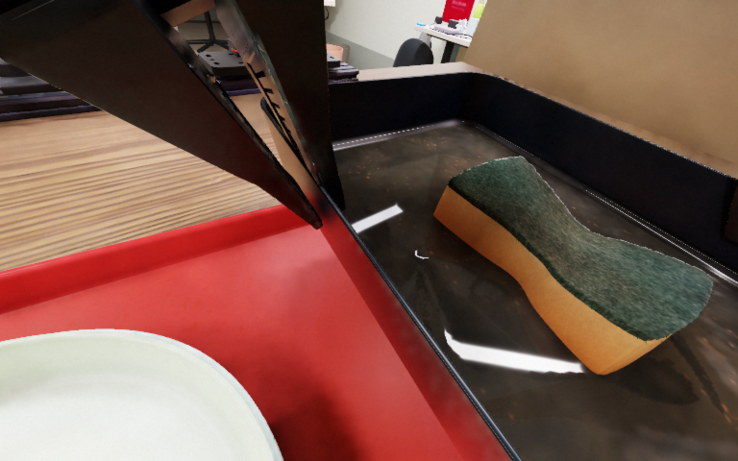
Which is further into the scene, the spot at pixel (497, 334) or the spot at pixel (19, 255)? the spot at pixel (19, 255)
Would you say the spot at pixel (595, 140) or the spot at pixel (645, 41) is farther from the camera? the spot at pixel (645, 41)
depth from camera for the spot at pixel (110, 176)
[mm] about 218 mm
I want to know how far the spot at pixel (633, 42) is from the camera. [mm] about 474 mm
